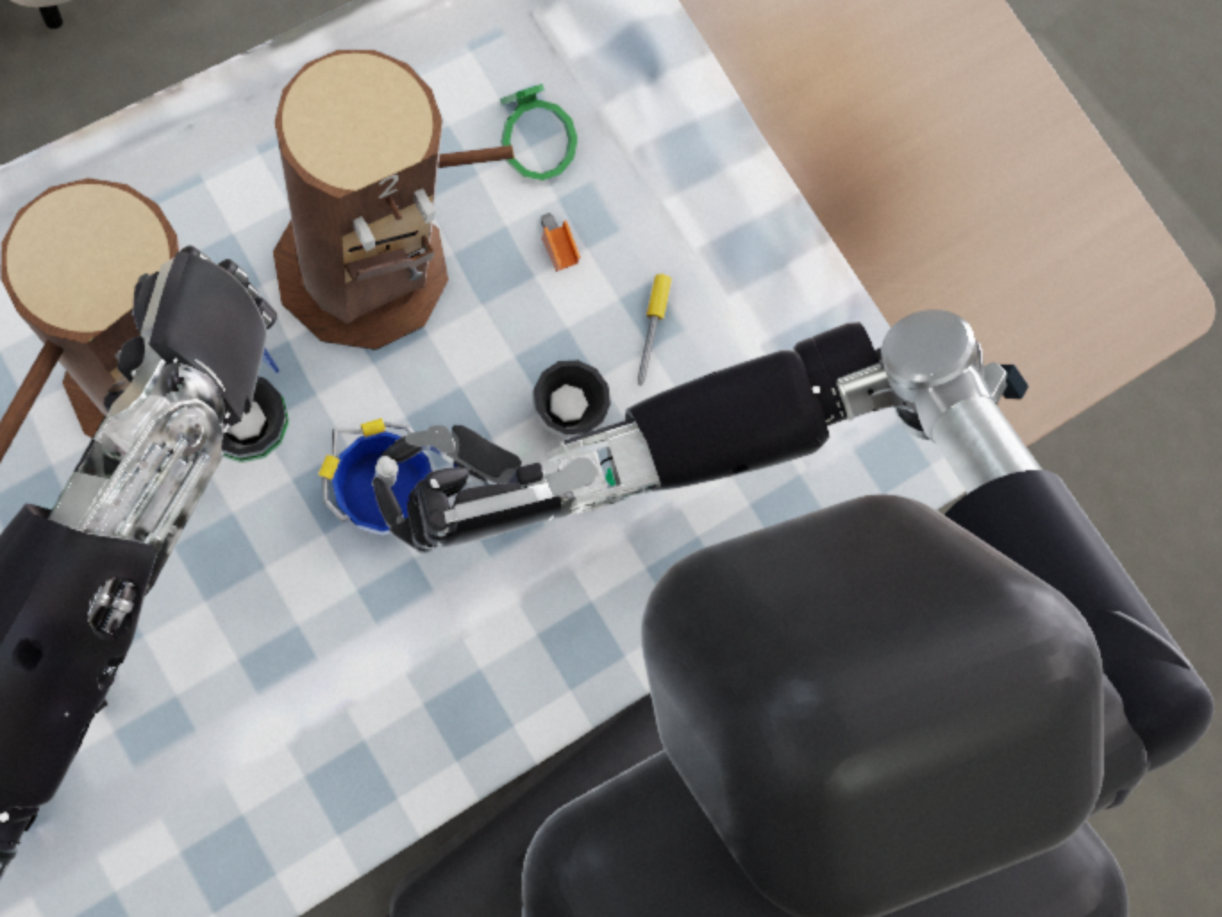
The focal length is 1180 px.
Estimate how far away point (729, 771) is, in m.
0.425
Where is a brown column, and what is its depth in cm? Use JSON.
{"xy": [365, 220], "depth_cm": 82.0}
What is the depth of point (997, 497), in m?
0.726
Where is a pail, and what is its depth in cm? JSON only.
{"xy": [356, 499], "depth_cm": 98.7}
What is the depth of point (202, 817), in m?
0.927
